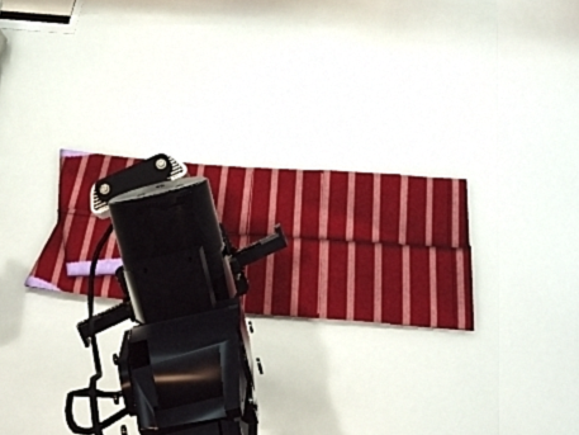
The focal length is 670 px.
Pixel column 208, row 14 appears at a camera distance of 791 millimeters.
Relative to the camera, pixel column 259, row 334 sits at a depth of 673 millimeters.
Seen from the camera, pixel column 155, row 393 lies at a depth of 313 millimeters.
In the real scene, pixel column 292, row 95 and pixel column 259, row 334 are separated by 266 millimeters, point to point.
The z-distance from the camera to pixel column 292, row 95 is 755 millimeters.
